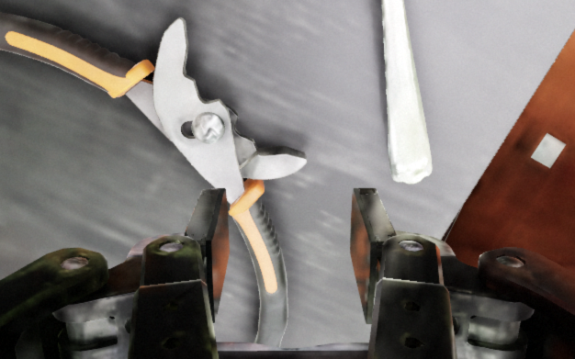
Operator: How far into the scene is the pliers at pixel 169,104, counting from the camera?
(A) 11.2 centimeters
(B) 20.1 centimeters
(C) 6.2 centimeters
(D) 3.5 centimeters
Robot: (B)
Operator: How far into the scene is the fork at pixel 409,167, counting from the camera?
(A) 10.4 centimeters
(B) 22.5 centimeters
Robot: (B)
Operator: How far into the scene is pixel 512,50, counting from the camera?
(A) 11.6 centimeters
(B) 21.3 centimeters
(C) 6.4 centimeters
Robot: (B)
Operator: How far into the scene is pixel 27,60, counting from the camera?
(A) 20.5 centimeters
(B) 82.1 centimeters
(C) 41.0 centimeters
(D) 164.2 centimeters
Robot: (A)
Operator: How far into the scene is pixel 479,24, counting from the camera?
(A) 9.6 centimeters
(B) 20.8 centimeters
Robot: (B)
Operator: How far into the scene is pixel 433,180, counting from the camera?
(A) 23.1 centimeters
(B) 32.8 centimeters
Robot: (A)
